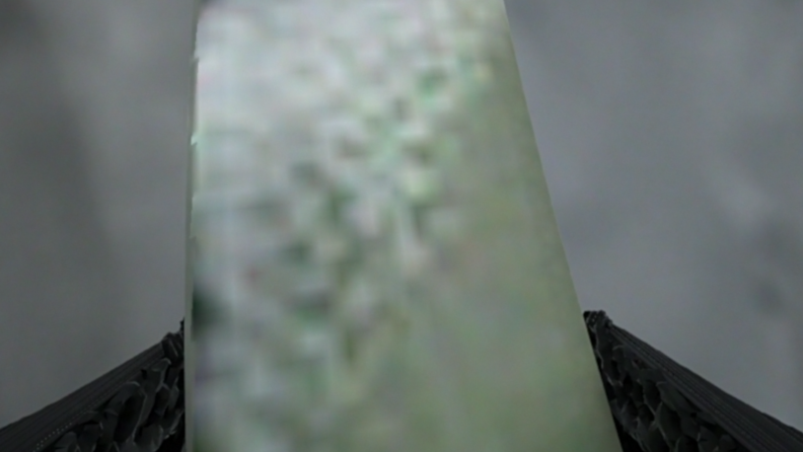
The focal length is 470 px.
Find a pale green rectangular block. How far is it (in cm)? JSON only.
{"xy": [422, 280], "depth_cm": 7.5}
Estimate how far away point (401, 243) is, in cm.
7.6
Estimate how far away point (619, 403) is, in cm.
7.8
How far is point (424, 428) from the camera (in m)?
0.068
